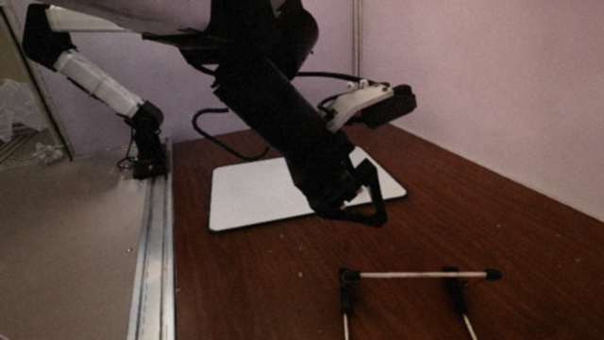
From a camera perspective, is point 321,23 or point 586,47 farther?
point 321,23

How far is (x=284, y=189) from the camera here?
718 millimetres

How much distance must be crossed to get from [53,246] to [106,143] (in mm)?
544

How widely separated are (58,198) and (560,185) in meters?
1.109

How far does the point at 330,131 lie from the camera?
0.301m

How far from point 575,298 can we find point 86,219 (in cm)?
85.1

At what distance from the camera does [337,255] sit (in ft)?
1.708

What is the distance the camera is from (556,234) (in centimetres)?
52.8

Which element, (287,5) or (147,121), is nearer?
(287,5)

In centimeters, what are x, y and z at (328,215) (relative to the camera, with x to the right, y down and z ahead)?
(2.4, 4.2, 29.0)

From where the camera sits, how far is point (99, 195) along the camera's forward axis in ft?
2.490

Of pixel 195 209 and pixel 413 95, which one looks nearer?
pixel 413 95

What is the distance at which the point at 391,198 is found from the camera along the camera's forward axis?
0.649 meters

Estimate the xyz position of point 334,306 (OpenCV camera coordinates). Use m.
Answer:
(0.044, 0.185, 0.432)

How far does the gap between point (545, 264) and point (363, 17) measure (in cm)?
98.9

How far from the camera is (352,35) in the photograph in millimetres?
1199

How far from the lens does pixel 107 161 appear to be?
3.102 ft

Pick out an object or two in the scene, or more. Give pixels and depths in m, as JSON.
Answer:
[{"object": "whiteboard stand", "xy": [452, 286], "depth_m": 0.417}]
